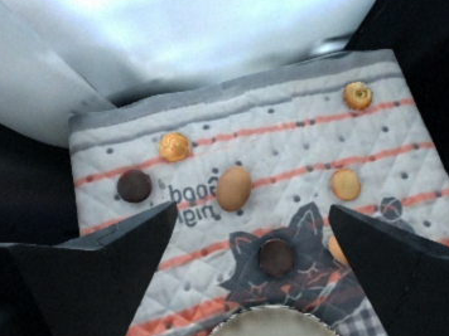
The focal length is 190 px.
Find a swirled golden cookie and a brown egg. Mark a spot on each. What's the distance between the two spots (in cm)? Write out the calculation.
Swirled golden cookie: at (174, 145), depth ≈ 26.4 cm
Brown egg: at (239, 189), depth ≈ 22.2 cm
Offset across the image ≈ 10.5 cm
Depth offset = 26.4 − 22.2 = 4.2 cm
Distance = √(offset across the image² + depth offset²) = √(10.5² + 4.2²) = 11.3 cm
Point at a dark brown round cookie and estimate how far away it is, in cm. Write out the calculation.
Position in the image: (136, 188)
Edges: (117, 186), (152, 186)
Span in the image = 152 − 117 = 35 px
Actual span ≈ 4.7 cm
Depth = focal length × actual span ÷ span in the image = 190 × 4.7 ÷ 35 = 25.5 cm
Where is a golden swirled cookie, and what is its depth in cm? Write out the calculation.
Position in the image: (363, 97)
Edges: (346, 86), (368, 107)
Span in the image = √((368 − 346)² + (107 − 86)²) = 30 px
Actual span ≈ 4.3 cm
Depth = focal length × actual span ÷ span in the image = 190 × 4.3 ÷ 30 = 27.2 cm
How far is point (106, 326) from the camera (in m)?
0.06
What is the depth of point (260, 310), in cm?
22.8
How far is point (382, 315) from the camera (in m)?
0.07
